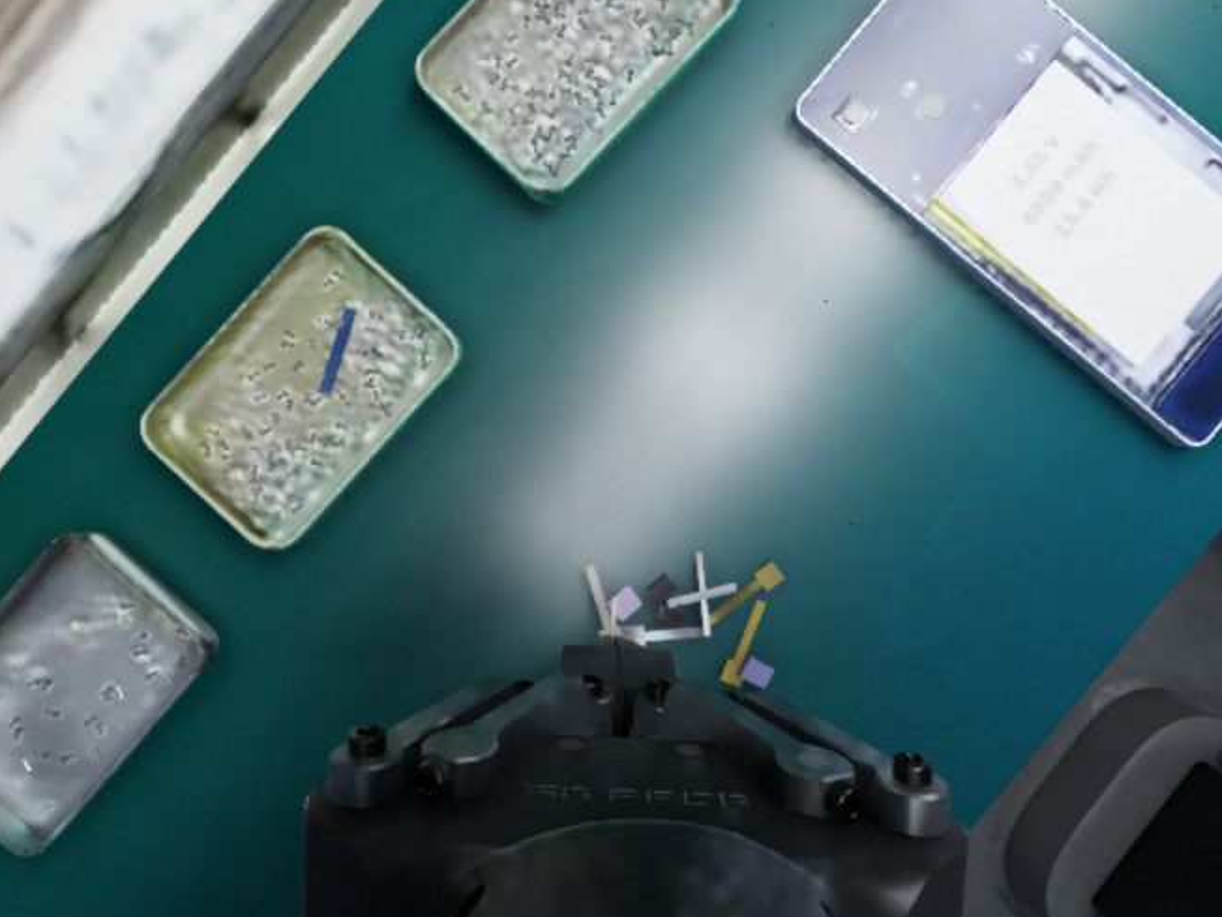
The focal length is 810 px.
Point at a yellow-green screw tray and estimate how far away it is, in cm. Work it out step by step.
Pixel: (235, 449)
Endpoints: (202, 498), (399, 283)
Size in pixels = √((399 − 202)² + (498 − 283)²) = 292 px
Physical size ≈ 9.1 cm
Depth = focal length × physical size / size in pixels = 810 × 9.1 / 292 = 25.2 cm
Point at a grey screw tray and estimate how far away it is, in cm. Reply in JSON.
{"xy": [17, 764], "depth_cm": 26.2}
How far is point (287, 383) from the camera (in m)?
0.261
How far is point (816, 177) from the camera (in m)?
0.263
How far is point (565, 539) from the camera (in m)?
0.264
